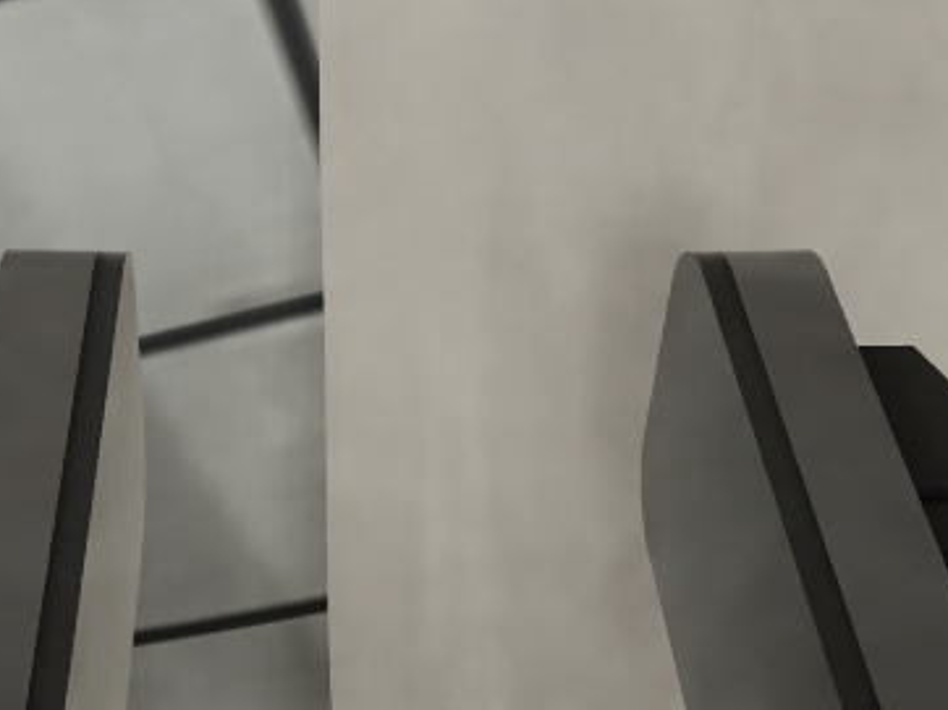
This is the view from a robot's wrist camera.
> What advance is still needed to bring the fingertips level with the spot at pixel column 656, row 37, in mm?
48 millimeters
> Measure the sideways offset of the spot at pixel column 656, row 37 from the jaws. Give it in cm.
right by 2.2 centimeters
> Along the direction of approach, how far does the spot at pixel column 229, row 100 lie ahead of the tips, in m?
0.048 meters
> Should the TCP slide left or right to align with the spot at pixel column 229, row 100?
left
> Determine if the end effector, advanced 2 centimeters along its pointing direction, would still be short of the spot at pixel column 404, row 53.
yes
